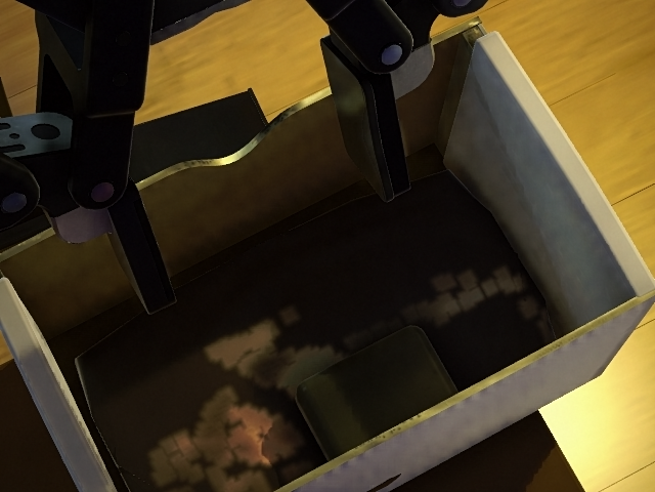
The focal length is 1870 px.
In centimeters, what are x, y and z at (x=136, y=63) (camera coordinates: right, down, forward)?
(-3.7, -3.5, 35.9)

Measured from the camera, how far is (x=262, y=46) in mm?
2161

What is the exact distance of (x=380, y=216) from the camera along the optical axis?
1.684 ft

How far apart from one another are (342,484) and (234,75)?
5.624ft

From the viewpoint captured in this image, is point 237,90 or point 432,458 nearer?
point 432,458

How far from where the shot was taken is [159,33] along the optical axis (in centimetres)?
36.6

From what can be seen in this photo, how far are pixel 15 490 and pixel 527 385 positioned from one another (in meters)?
0.14

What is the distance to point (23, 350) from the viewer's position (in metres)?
0.43

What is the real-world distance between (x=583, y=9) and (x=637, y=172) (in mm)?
208

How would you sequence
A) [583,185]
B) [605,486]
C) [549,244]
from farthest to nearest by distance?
[605,486] > [549,244] > [583,185]

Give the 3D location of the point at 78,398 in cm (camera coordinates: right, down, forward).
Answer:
(-6.8, 4.2, 51.4)

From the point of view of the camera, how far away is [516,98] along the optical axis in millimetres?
456

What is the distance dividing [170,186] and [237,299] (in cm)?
5.2

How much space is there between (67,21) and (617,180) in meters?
1.81

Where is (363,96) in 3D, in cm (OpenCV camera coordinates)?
(0.8, -3.2, 40.0)

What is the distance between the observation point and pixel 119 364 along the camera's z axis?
49.8 cm

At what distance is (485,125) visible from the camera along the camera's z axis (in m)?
0.48

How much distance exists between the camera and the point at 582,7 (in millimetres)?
2190

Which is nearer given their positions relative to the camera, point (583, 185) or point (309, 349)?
point (583, 185)

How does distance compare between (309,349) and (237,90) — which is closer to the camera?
(309,349)

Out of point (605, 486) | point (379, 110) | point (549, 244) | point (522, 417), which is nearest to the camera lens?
point (379, 110)

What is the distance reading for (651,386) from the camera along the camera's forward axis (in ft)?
6.74

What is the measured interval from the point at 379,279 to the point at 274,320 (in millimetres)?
30
